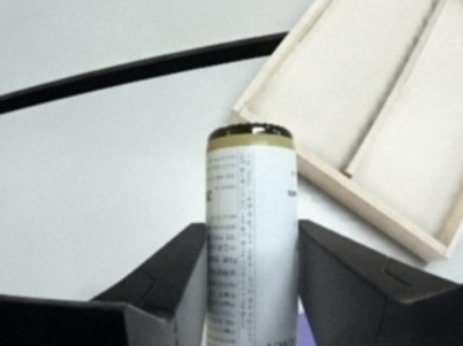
Prompt: fingertips to the wooden tray at 431,47 under 0.6 metres?
Response: yes

